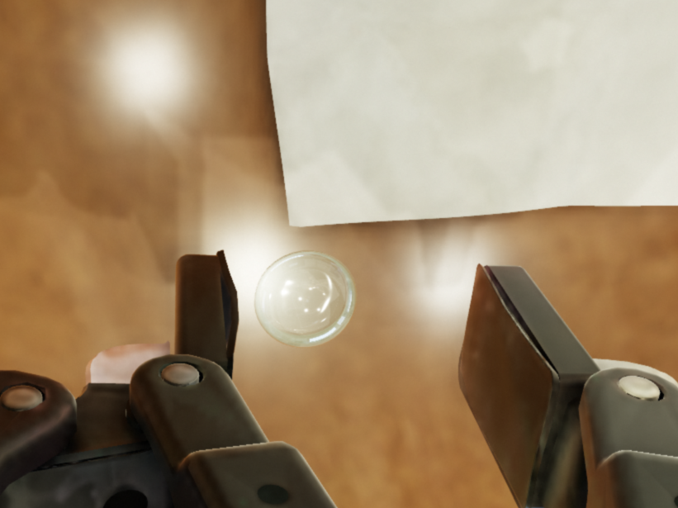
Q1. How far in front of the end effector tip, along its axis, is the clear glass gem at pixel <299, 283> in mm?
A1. approximately 10 mm

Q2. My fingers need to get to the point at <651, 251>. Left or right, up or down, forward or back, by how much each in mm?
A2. right by 57 mm / up by 3 mm / forward by 19 mm

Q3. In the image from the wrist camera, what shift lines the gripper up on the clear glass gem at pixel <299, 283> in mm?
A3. left by 6 mm / up by 1 mm

